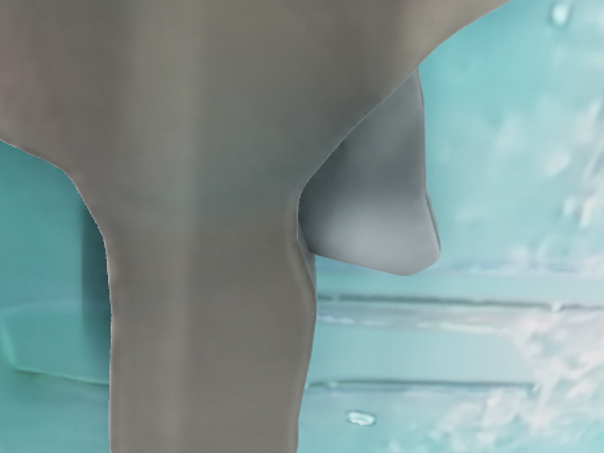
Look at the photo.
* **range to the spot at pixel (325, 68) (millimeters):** 131
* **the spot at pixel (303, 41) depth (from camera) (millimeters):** 128
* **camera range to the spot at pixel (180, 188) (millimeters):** 143
